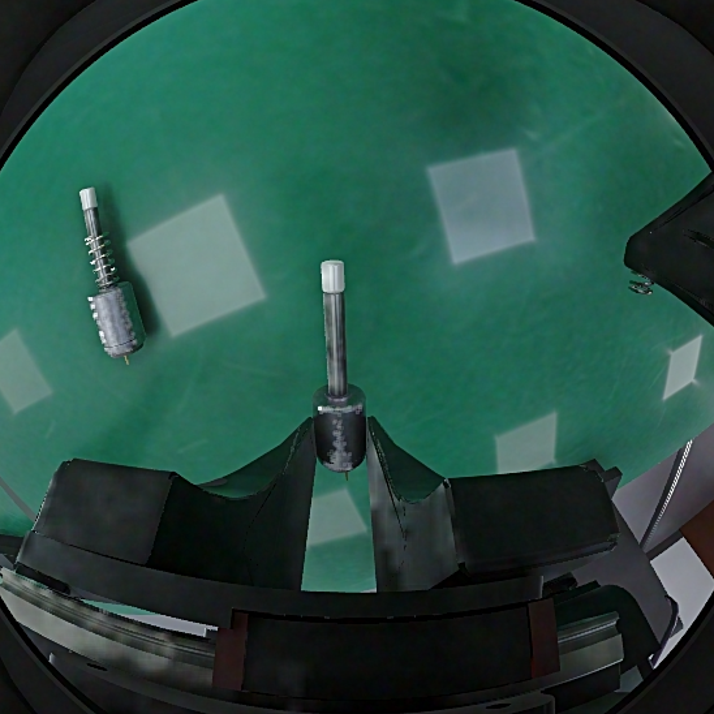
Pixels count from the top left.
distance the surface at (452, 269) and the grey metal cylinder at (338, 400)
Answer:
9.2cm
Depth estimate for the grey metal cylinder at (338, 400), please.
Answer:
13.2cm
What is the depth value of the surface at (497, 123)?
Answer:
14.3cm
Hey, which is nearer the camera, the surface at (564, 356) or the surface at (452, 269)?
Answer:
the surface at (452, 269)
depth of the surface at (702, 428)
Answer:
28.6cm
